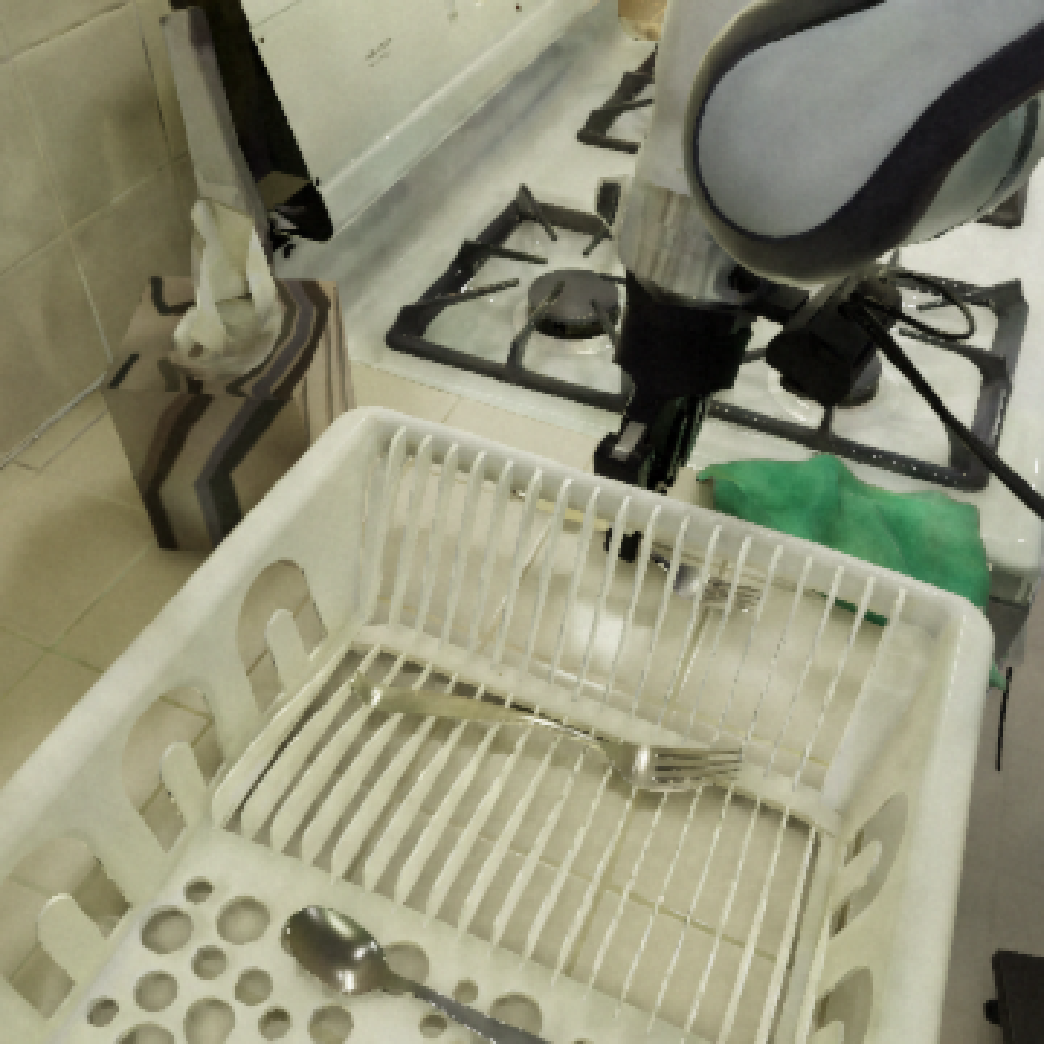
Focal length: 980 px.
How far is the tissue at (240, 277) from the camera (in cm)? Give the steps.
Physical size ≈ 4.2 cm
Endpoints: (192, 276), (272, 278)
Size in the image = √((272 − 192)² + (278 − 276)²) = 80 px
Distance = focal length × physical size ÷ size in the image = 980 × 4.2 ÷ 80 = 51.5 cm
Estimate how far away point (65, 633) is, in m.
0.56
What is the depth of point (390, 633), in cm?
55.3
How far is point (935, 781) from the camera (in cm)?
39.2
